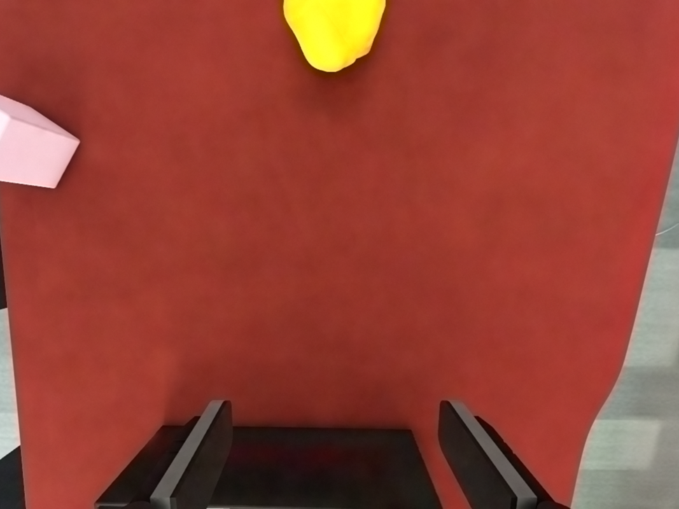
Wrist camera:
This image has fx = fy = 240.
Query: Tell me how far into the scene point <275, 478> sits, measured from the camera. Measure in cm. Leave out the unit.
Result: 18.9
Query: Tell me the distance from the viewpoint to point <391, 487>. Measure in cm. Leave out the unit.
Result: 19.0
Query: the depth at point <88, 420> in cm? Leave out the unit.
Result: 22.4
